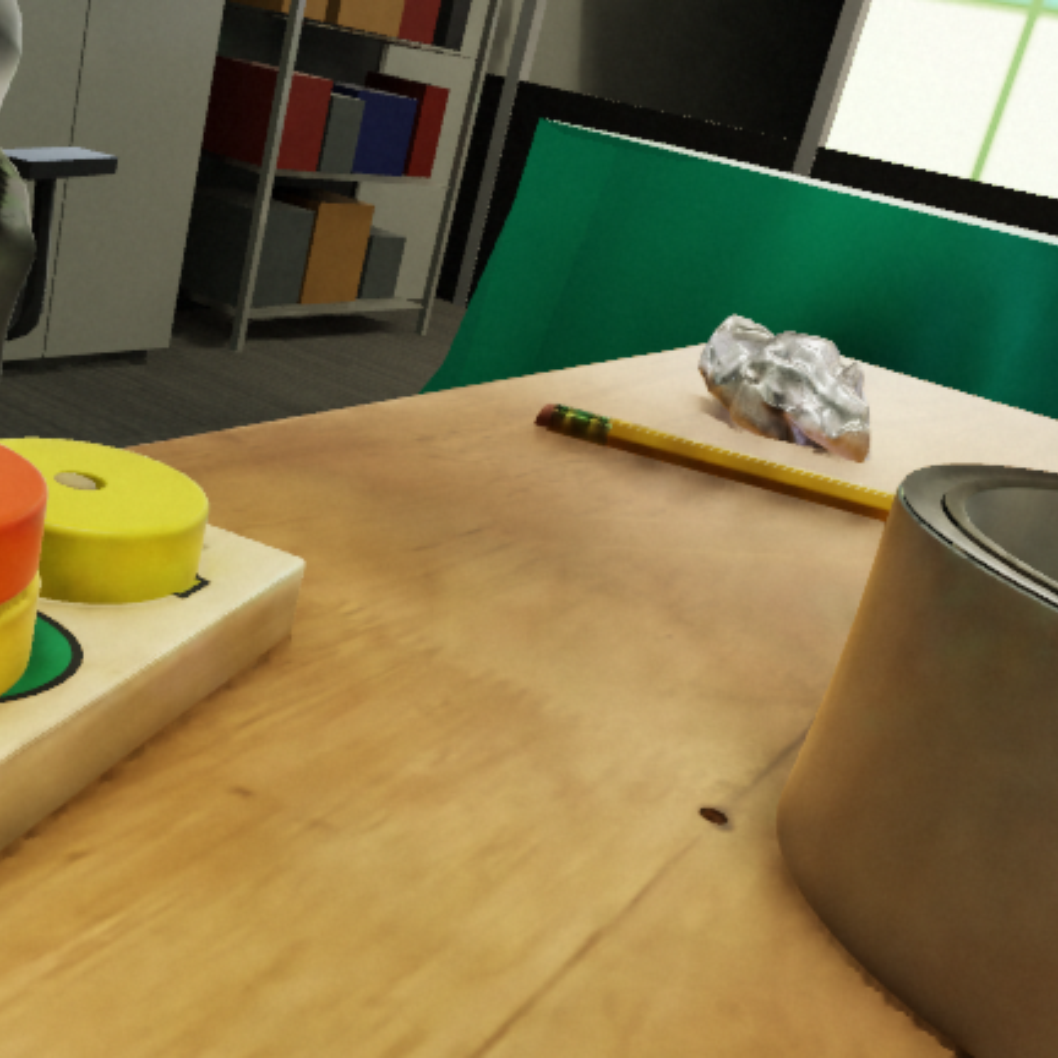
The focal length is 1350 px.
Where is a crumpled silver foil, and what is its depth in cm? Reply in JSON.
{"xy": [833, 405], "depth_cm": 39.3}
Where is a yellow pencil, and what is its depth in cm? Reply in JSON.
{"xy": [611, 429], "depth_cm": 34.8}
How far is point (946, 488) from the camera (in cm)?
17.4
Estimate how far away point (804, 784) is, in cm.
17.1
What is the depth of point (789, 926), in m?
0.159
